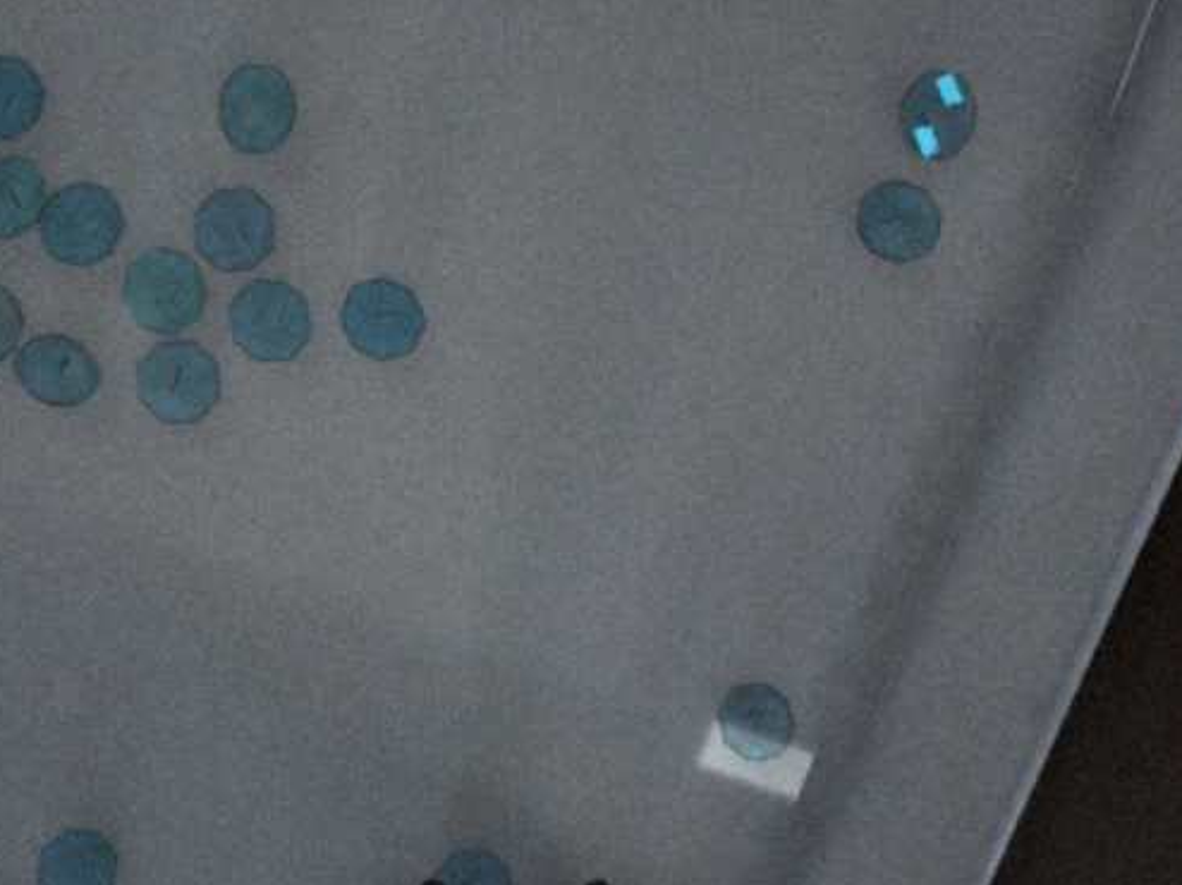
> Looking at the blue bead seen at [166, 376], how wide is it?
roughly 1.1cm
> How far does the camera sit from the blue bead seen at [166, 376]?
roughly 19.0cm
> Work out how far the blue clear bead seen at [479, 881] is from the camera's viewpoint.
roughly 20.4cm
